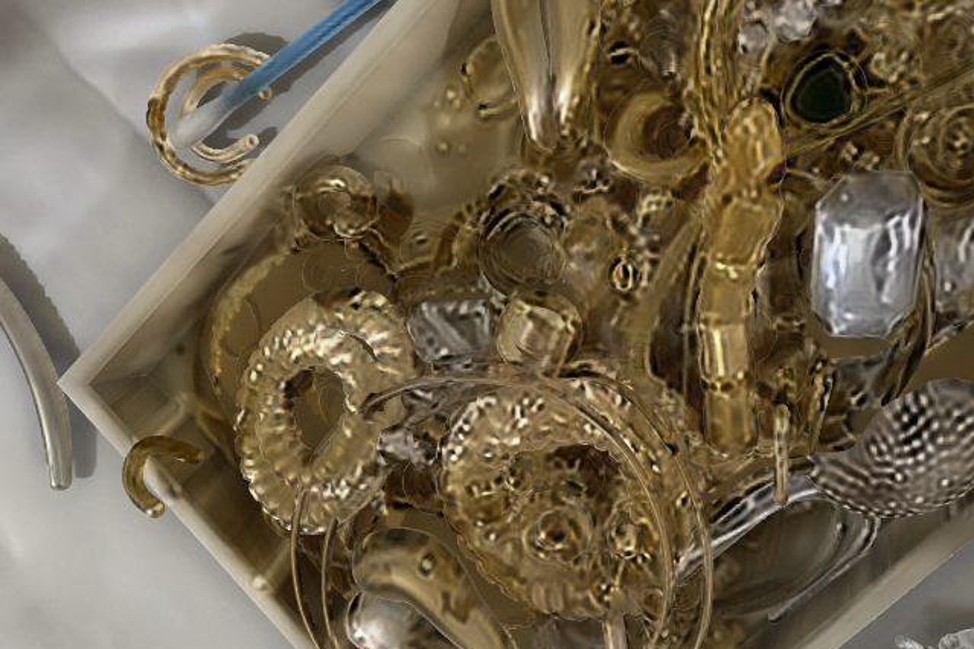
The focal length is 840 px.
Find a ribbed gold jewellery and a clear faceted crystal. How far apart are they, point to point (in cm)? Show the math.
Ribbed gold jewellery: at (264, 399), depth ≈ 15.1 cm
Clear faceted crystal: at (852, 288), depth ≈ 12.8 cm
Difference in the image plane ≈ 10.0 cm
Depth difference = 15.1 − 12.8 = 2.3 cm
Distance = √(difference in the image plane² + depth difference²) = √(10.0² + 2.3²) = 10.3 cm
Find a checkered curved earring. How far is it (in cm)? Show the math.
Position in the image: (890, 456)
Opposite edges: (882, 408), (943, 507)
Size in pixels = √((943 − 882)² + (507 − 408)²) = 116 px
Physical size ≈ 1.7 cm
Depth = focal length × physical size ÷ size in pixels = 840 × 1.7 ÷ 116 = 12.3 cm
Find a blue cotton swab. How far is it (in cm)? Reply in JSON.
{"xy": [197, 122], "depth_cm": 15.3}
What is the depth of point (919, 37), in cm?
13.0
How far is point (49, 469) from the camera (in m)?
0.168
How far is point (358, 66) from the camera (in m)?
0.138
